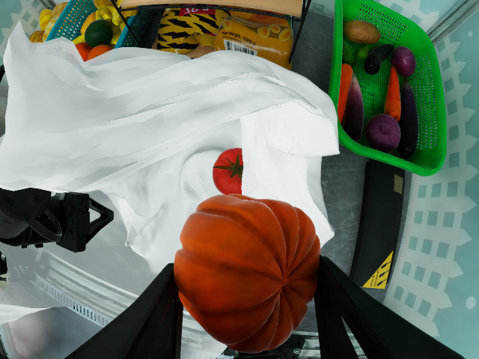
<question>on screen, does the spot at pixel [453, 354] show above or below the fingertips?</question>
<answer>below</answer>
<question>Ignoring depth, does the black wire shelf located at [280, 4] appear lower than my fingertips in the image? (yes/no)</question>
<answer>no</answer>
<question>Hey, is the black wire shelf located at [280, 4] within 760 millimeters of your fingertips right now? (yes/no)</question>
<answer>yes</answer>
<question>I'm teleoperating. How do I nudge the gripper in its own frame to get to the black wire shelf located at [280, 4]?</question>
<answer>right 57 millimeters, up 176 millimeters, forward 263 millimeters</answer>
